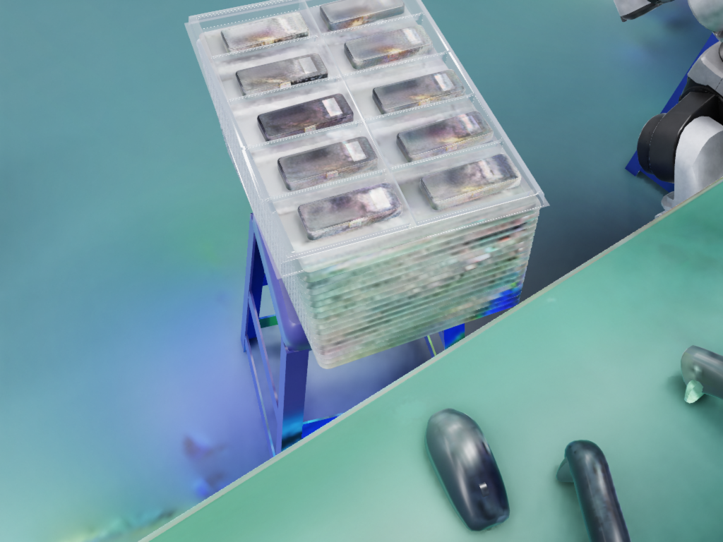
[request] In this picture, how far from the camera is the blue stool at pixel 295,399 (centimetres)?
[reply] 127.4 cm
[request] The black barcode scanner at pixel 587,471 is how far from the blue stool at pixel 295,399 (centimetres)?
[reply] 63.3 cm
[request] camera to the black mouse at pixel 458,476 distance pls
Give it in centimetres.
[reply] 74.0 cm
